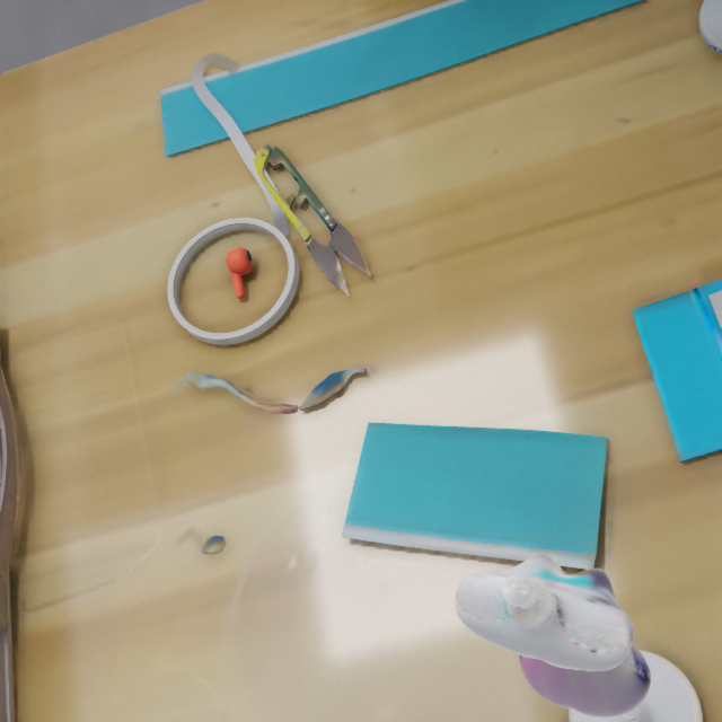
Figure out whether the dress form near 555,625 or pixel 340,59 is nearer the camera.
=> dress form near 555,625
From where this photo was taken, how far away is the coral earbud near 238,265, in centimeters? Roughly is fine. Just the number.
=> 72
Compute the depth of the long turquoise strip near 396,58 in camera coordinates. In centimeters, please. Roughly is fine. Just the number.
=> 77
